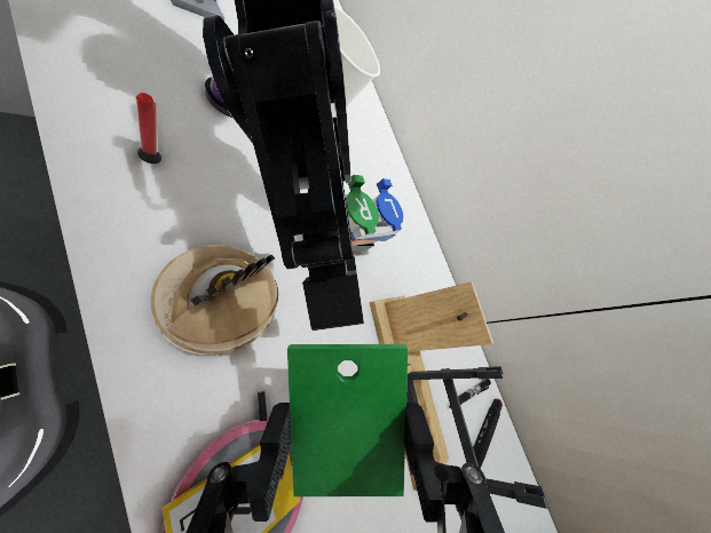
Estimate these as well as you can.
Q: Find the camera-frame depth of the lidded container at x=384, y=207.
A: 259 millimeters
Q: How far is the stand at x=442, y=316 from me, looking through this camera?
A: 260 millimeters
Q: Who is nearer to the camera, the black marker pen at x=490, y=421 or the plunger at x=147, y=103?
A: the plunger
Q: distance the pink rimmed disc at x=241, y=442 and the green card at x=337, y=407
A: 121 millimeters
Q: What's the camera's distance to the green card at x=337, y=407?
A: 103 millimeters
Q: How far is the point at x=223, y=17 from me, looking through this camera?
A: 285 millimeters
